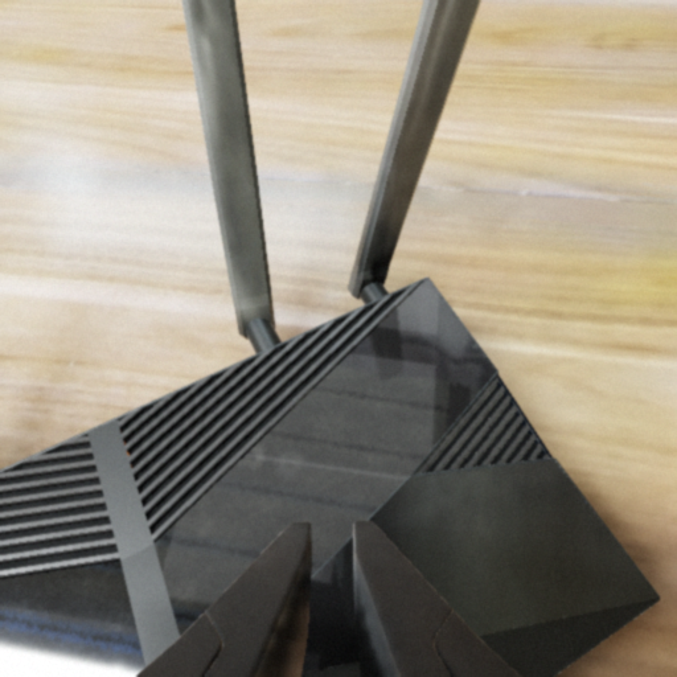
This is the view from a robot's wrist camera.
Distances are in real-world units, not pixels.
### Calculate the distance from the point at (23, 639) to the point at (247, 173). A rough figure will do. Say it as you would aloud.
Fifteen centimetres.

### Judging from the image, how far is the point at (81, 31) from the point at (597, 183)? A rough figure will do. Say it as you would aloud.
Thirty-nine centimetres.

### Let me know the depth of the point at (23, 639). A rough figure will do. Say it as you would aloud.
Thirteen centimetres.

